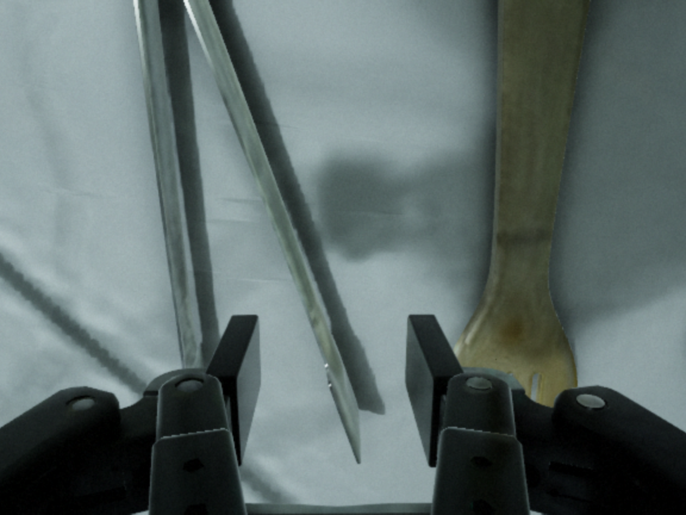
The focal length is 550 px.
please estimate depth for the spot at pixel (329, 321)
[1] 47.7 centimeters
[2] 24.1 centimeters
2

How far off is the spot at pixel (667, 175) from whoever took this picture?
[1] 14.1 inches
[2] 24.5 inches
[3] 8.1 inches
3

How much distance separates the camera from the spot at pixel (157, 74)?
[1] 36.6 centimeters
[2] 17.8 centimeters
2

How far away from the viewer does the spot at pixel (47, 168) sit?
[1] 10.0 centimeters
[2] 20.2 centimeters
2

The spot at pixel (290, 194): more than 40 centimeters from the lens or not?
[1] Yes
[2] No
2

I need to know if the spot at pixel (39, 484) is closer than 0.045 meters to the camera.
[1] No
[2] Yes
1

